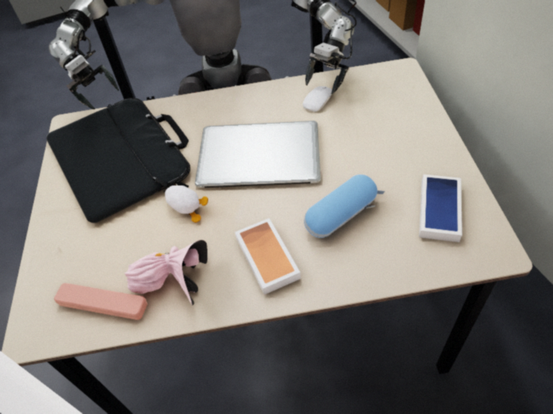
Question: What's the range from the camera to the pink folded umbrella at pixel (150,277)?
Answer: 106 cm

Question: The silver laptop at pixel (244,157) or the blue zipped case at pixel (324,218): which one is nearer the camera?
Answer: the blue zipped case

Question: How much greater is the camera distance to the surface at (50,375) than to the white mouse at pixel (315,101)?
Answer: 37 cm

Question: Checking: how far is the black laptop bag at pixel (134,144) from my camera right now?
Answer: 137 cm

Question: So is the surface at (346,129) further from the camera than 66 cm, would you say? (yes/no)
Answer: yes

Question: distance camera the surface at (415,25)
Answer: 272 cm

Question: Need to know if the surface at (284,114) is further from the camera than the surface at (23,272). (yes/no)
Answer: yes

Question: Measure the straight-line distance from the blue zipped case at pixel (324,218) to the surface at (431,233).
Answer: 24 cm

